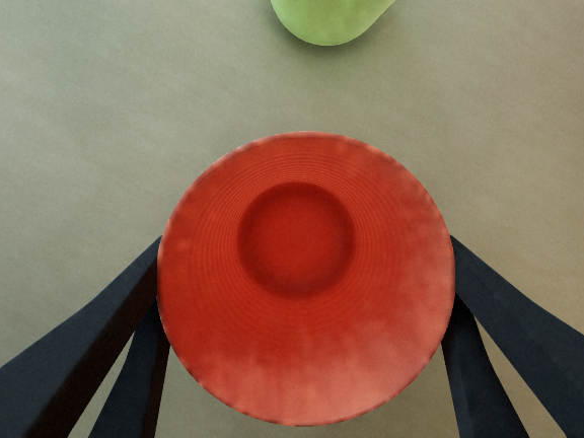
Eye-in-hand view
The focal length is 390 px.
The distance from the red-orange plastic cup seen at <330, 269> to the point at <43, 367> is 133 millimeters.
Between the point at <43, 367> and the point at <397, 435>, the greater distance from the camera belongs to the point at <397, 435>.
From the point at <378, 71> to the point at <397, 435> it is 196 millimeters.
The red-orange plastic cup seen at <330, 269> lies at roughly 183 millimeters from the camera.
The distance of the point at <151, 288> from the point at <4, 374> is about 35 millimeters.
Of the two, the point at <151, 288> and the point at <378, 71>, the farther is the point at <378, 71>.
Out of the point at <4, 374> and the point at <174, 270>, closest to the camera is the point at <4, 374>.
